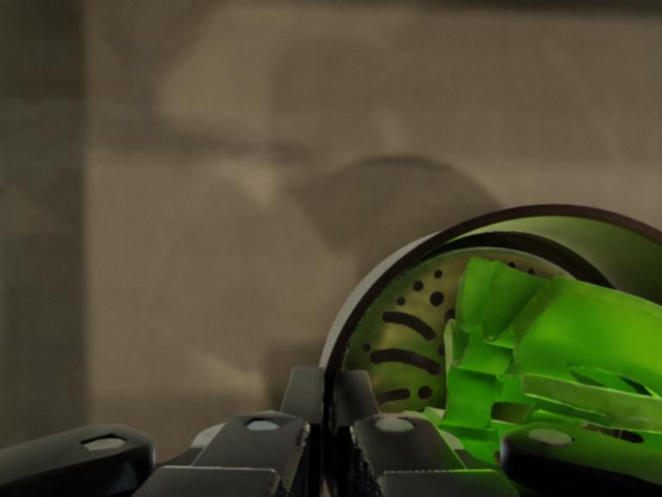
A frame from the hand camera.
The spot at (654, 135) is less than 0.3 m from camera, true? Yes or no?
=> yes
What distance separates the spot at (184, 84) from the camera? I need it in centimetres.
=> 15.0 cm
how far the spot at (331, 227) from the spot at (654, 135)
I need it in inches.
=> 3.8 in
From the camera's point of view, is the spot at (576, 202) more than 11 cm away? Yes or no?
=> yes
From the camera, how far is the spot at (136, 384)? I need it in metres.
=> 0.153 m
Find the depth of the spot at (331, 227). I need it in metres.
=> 0.154 m
